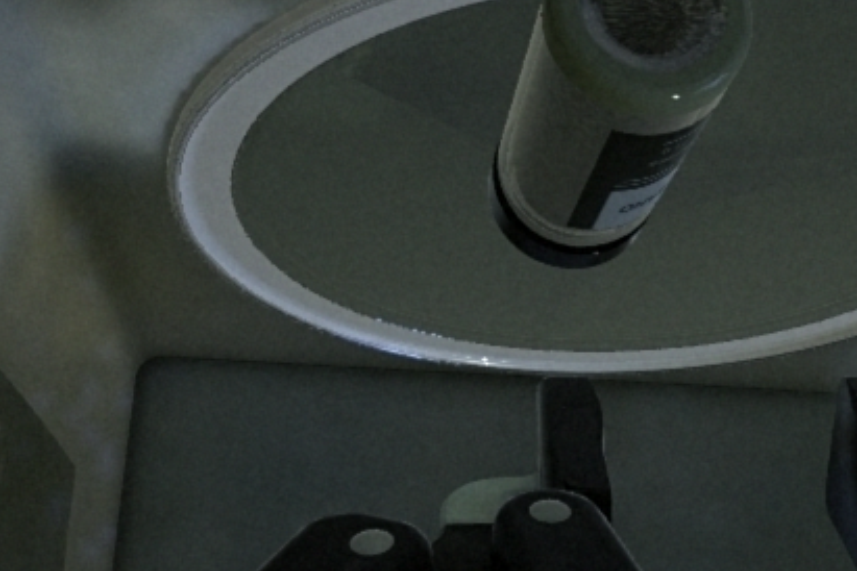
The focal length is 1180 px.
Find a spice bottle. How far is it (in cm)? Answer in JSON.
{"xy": [580, 109], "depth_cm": 24.5}
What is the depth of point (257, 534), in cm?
50.3
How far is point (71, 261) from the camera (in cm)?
37.2
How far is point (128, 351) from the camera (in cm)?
48.8
